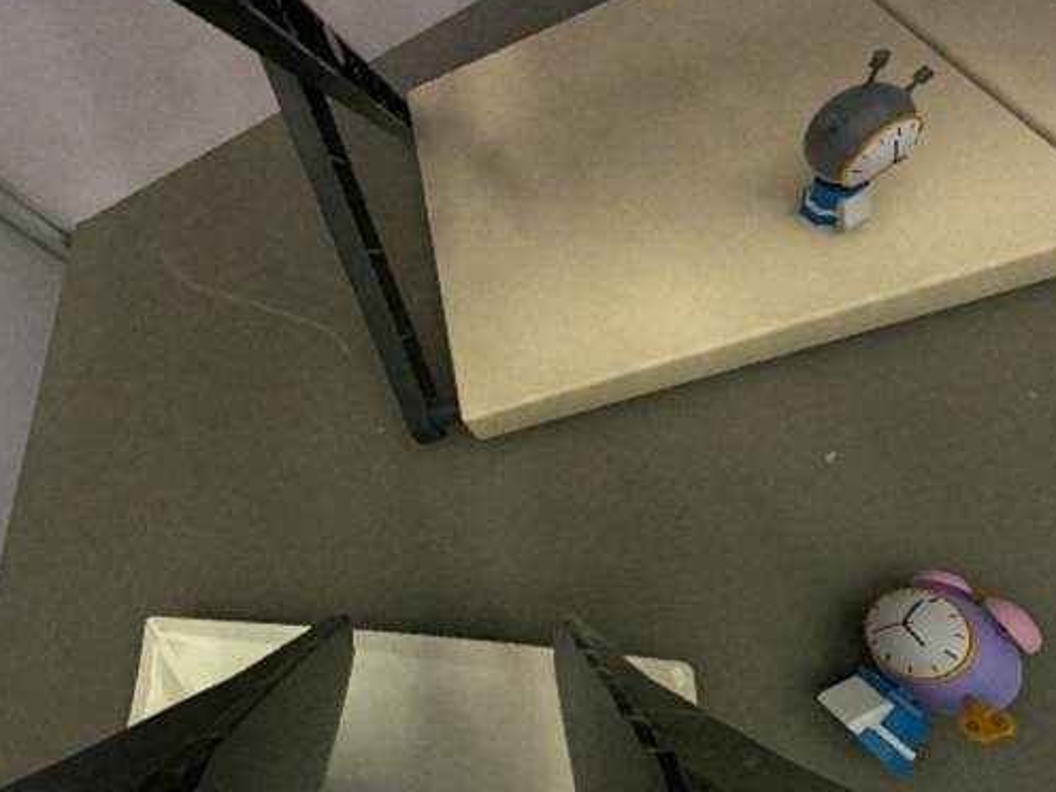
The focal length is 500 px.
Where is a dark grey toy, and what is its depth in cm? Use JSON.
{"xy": [856, 120], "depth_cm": 15.2}
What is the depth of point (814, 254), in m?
0.184
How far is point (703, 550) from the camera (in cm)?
17.4
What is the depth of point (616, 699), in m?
0.070
